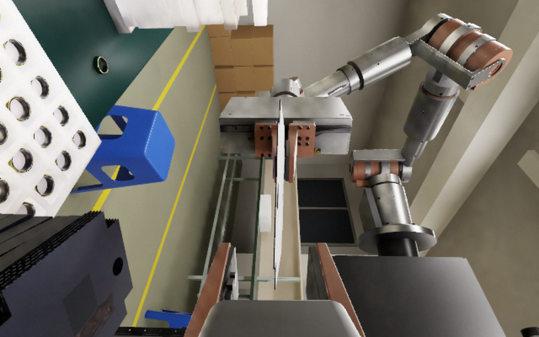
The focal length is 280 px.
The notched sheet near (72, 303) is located 158 mm from the end effector's fingertips.
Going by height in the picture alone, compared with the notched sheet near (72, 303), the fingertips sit higher.
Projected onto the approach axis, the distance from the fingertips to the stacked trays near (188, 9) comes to 365 mm.
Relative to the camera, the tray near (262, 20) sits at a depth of 410 mm.
